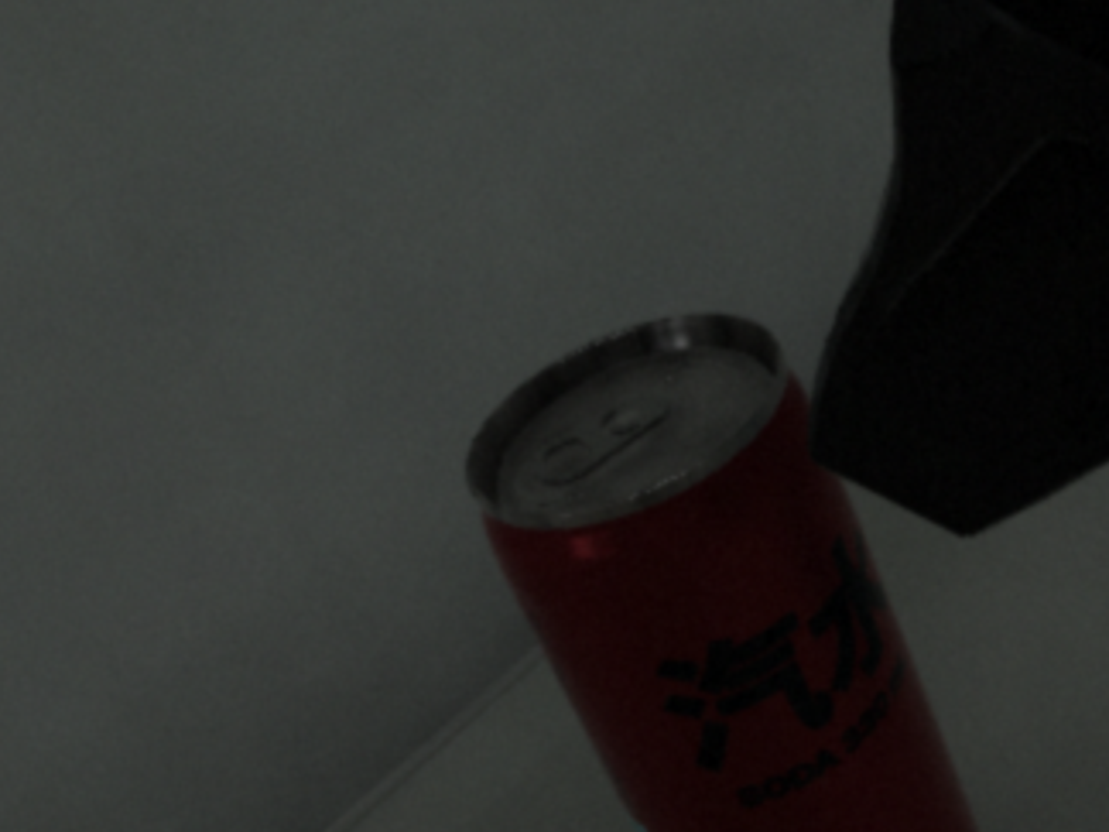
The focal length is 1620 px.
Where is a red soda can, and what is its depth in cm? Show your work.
Location: (710, 734)
Opposite edges: (619, 797), (910, 652)
Apparent span = √((910 - 619)² + (797 - 652)²) = 325 px
Actual span ≈ 5.4 cm
Depth = focal length × actual span / apparent span = 1620 × 5.4 / 325 = 26.9 cm
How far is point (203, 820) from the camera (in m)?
0.402
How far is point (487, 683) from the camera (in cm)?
45.4
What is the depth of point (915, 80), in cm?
12.0
